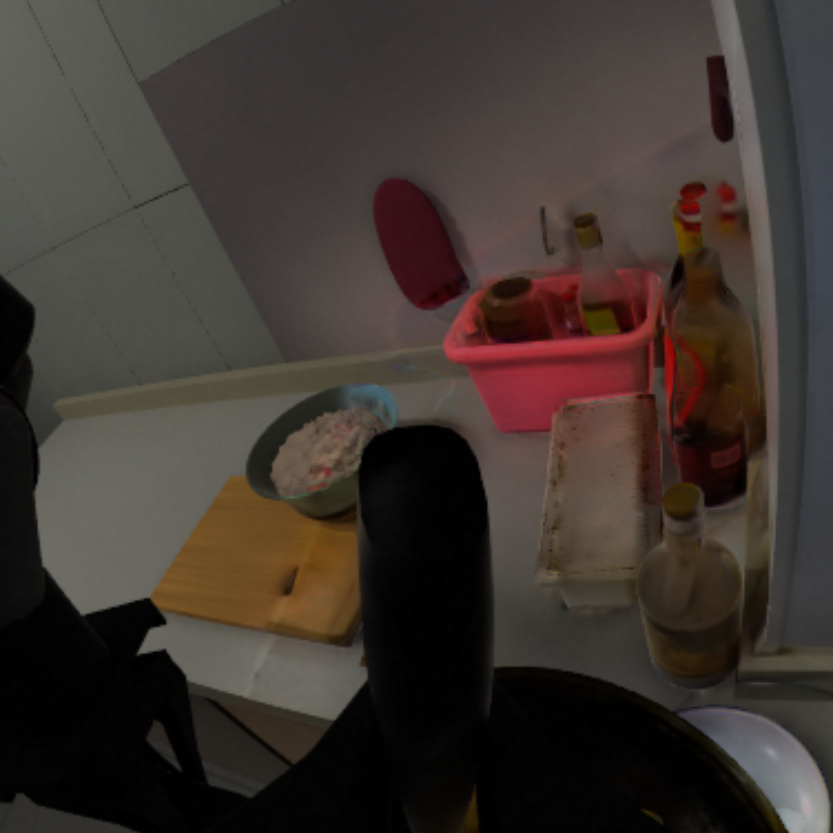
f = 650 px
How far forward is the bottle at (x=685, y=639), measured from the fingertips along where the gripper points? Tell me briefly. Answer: 30.0 centimetres.
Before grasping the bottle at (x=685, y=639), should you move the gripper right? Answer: Yes
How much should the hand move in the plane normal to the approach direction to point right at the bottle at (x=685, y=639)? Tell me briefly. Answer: Move the gripper 20.3 centimetres right and 22.4 centimetres down.
